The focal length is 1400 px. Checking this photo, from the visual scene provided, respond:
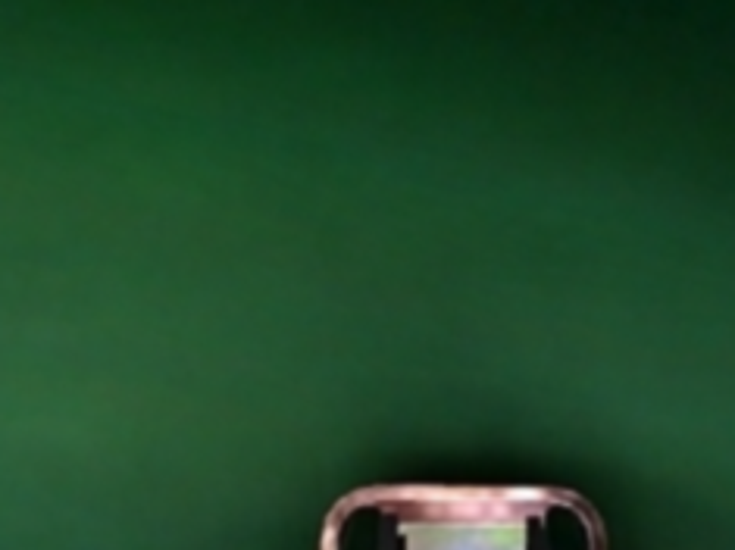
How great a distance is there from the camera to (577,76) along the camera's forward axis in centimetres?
22.4

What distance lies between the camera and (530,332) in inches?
8.56

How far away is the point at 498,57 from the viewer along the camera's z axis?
22.5cm

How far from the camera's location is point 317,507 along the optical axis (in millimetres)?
215

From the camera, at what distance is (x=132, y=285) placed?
0.22 m

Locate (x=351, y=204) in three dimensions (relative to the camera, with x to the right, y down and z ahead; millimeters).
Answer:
(-2, -11, 223)

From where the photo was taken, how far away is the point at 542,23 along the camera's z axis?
0.23 m

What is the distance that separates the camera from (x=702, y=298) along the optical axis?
21.7 centimetres

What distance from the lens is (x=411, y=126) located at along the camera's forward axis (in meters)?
0.22

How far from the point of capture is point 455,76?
0.739 feet
